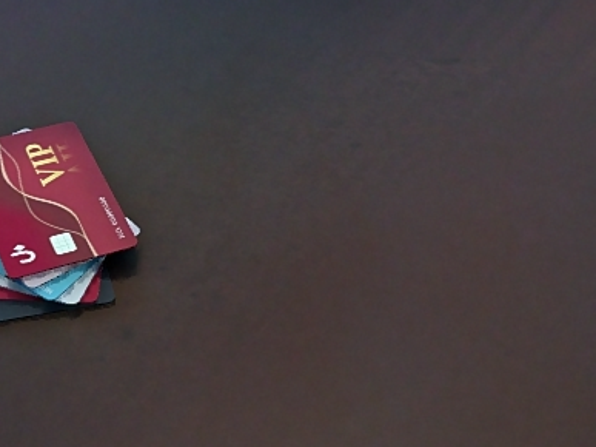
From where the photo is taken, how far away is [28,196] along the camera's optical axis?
574 millimetres

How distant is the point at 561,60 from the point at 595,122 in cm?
5.0

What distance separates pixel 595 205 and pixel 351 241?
113 millimetres

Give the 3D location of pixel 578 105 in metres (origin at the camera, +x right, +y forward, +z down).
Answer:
(0.135, 0.668, -0.057)

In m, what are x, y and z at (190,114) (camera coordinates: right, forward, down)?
(-0.050, 0.645, -0.051)

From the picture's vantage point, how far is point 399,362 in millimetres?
540

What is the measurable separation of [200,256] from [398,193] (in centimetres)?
9.6

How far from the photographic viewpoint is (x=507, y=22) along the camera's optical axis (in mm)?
717

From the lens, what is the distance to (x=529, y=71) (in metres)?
0.686

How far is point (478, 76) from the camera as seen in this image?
680 millimetres

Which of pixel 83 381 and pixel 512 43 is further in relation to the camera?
pixel 512 43

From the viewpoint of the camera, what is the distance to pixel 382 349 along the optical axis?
545 millimetres

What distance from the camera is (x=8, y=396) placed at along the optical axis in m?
0.515

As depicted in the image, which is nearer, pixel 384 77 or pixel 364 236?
pixel 364 236

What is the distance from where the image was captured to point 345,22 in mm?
708

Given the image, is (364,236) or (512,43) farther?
(512,43)

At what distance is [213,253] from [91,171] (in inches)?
2.51
